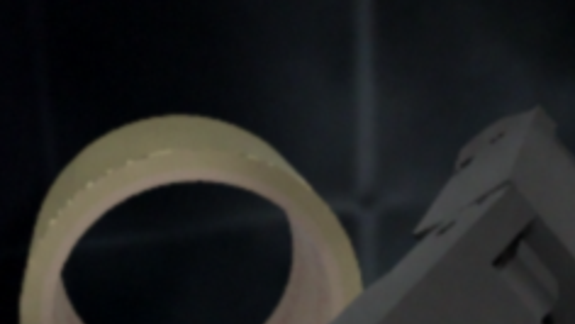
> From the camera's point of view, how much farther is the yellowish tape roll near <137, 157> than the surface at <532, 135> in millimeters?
62 millimetres
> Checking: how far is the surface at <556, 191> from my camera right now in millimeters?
147 millimetres
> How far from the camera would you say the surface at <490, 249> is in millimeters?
120 millimetres
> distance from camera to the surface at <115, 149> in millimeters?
238 millimetres
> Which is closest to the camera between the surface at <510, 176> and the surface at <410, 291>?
the surface at <410, 291>
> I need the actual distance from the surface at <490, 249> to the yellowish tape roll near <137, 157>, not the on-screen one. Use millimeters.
121 millimetres
